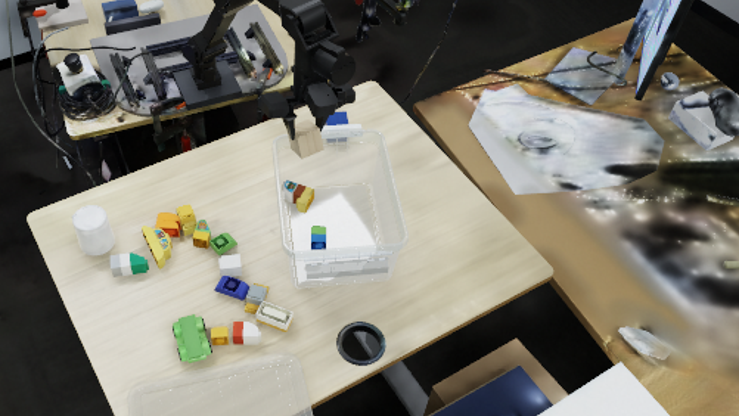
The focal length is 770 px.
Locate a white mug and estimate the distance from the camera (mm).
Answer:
(96, 219), 1518 mm

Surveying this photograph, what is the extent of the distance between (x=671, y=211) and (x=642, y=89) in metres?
0.320

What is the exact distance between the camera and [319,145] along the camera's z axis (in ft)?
5.051

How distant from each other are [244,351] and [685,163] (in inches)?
49.42

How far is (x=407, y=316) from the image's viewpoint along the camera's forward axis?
5.019 ft

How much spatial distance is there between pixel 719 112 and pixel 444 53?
1.585m

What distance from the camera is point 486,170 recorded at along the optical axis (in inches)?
76.53

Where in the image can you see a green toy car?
[191,342]

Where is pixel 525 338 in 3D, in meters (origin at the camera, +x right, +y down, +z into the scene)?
(0.505, 0.423, 2.521)

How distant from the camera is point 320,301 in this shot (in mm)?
1535

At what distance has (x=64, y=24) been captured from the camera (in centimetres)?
200.9

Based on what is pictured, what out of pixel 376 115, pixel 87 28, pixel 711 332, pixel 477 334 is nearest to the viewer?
pixel 711 332

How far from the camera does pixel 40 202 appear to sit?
8.799 feet

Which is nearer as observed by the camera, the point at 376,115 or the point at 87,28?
the point at 376,115

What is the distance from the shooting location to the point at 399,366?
2.294 meters

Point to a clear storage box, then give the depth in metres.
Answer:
(378, 224), 1.664 metres

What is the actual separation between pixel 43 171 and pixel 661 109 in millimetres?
2096

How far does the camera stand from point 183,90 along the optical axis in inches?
73.31

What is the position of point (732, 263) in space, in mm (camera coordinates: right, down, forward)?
(820, 125, 1784)

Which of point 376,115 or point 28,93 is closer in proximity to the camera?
point 376,115
